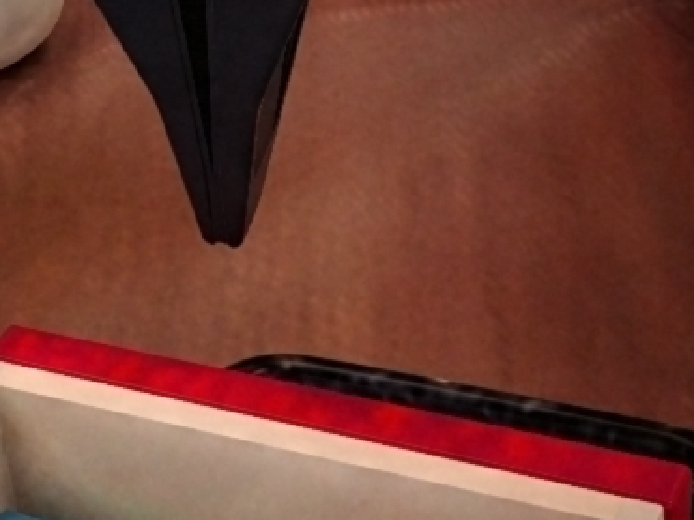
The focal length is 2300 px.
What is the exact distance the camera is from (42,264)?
0.533 metres

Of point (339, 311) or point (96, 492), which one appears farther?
point (339, 311)

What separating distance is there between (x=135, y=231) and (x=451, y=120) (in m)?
0.087

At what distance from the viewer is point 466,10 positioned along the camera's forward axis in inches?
24.43

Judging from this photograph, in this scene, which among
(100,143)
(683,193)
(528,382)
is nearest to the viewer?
(528,382)

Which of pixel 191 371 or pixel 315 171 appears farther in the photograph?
pixel 315 171

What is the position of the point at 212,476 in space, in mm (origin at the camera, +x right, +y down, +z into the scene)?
(-20, 32, 345)

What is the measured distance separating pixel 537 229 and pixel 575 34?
92mm

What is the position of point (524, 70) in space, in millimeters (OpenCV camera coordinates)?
(46, -49, 591)

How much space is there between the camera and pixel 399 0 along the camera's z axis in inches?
24.71

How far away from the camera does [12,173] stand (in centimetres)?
56.8

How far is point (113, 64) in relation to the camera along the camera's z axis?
61.0 centimetres

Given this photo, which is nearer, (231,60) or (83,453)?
(231,60)

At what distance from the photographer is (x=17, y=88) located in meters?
0.602

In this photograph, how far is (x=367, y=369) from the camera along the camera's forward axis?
42.0 centimetres

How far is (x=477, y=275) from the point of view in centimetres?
51.7

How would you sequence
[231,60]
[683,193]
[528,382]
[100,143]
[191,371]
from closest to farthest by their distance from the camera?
[231,60]
[191,371]
[528,382]
[683,193]
[100,143]

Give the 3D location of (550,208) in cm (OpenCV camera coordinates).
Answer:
(4.8, -1.2, 53.7)

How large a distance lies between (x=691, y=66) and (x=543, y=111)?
0.043 meters

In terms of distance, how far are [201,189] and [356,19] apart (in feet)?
0.918

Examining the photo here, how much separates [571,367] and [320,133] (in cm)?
11.5

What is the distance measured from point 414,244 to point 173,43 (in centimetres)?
20.5

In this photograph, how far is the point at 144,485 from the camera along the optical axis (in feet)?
1.155
